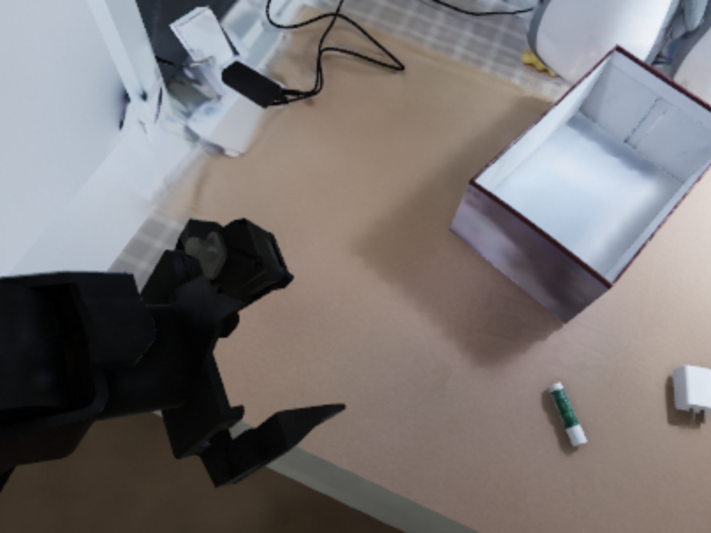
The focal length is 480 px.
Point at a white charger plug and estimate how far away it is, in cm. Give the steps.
Pixel: (687, 379)
Edge pixels: (693, 366), (697, 413)
Span in pixels = √((697 − 693)² + (413 − 366)²) = 47 px
Real span ≈ 5.4 cm
Depth = focal length × real span / span in pixels = 480 × 5.4 / 47 = 55.1 cm
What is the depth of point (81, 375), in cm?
21.9
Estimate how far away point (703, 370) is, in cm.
55.6
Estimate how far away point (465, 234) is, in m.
0.607
